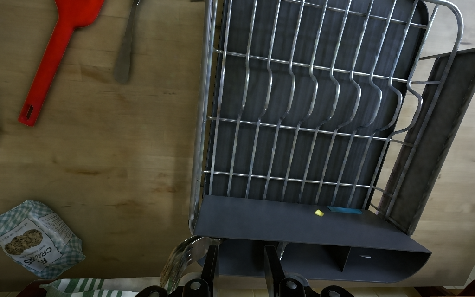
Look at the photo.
The silver utensil at column 125, row 49 relative to the end effector axis, up/down, as seen from the wrist camera? In centimetres, please.
Up by 22 centimetres

The red spatula at column 89, row 12 relative to the end effector axis, up/down, as seen from the wrist camera? In centimetres, please.
Up by 26 centimetres

The spot at pixel column 90, row 39 relative to the end effector axis, up/down, as seen from the wrist camera? In centimetres, please.
Up by 23 centimetres

The snack packet at column 47, row 255 is on the left or the right of the end effector?
Left

Would the gripper have to move left or right to meet the silver fork at column 201, row 248?
Left

How far do the fingertips need to slide left or right to match up with the blue bag clip at column 351, row 210? In centimetres, please.
Right by 19 centimetres

Lateral offset, tool tip to the silver utensil at column 125, row 49? In centimetres, please.
Left by 17 centimetres

distance from camera to the red spatula at column 89, row 12? In centimetres, please.
Around 28 centimetres

